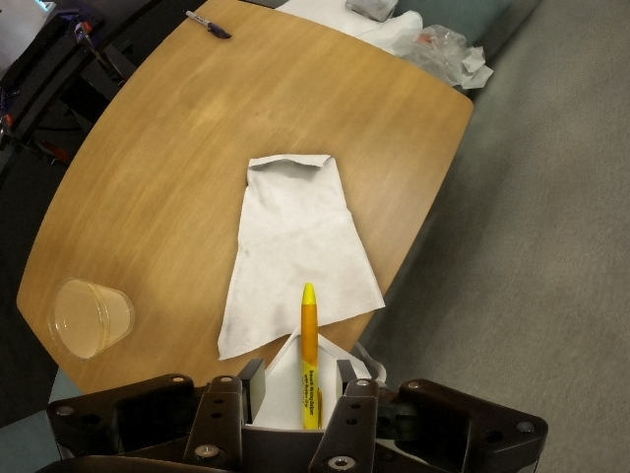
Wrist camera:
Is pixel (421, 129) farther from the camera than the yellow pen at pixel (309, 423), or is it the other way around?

pixel (421, 129)

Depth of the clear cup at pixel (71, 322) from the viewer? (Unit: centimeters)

24 cm

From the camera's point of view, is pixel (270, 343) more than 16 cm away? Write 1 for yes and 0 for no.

1

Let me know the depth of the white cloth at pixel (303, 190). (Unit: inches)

12 in

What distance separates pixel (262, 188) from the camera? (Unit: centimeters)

30 cm

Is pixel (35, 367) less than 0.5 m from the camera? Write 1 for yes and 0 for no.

0

